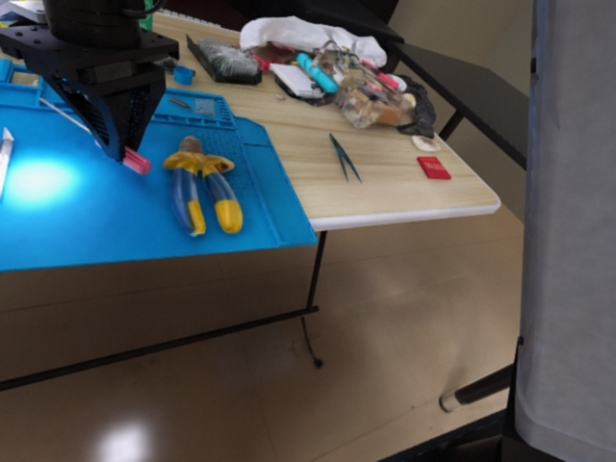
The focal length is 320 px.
- Estimate the distance between the camera and the point at (169, 132).
(A) 0.649 m
(B) 0.406 m
- (B)
- Where along the depth axis is the red handle screwdriver near (132, 160), counting from the camera?
(A) 0.152 m
(B) 0.554 m
(C) 0.290 m
(D) 1.056 m
- (C)
- From the bright blue bar near (327, 81), how far is the red handle screwdriver near (132, 160)?
(A) 0.049 m
(B) 0.100 m
(C) 0.205 m
(D) 0.421 m
- (D)
- how far away is the point at (106, 186) from the tweezers near (338, 149)
(A) 0.591 m
(B) 0.336 m
(C) 1.041 m
(D) 0.191 m
- (B)
